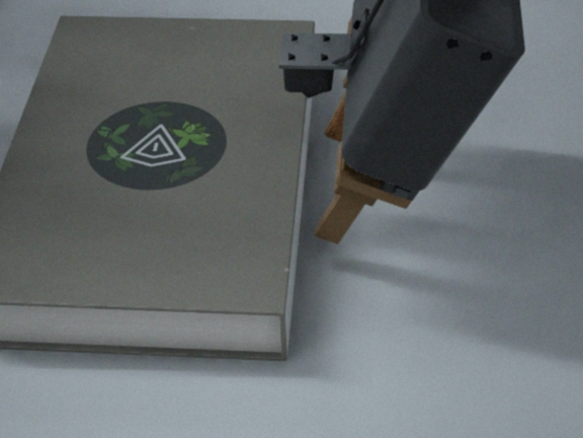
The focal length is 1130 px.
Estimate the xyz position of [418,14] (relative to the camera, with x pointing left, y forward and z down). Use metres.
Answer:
(-0.052, 0.464, -0.084)

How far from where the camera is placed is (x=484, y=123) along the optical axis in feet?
2.238

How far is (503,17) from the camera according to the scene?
48.4 cm

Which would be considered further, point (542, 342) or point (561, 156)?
point (561, 156)

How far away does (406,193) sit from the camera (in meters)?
0.524

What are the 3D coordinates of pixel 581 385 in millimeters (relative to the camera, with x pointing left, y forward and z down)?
(-138, 539, 79)

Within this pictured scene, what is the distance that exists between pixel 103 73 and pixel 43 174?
0.301 ft

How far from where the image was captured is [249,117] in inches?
24.97

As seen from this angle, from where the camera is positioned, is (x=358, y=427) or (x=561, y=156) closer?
(x=358, y=427)

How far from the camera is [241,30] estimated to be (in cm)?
69.5

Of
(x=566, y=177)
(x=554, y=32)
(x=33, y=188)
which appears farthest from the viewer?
(x=554, y=32)

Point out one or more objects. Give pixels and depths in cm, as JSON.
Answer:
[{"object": "grey book", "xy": [135, 259], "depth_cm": 55.6}]

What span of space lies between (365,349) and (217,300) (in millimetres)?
80

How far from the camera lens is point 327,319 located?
1.878 ft

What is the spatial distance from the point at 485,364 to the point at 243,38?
260mm

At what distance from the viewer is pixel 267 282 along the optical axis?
21.37 inches

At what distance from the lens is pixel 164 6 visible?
0.782 metres
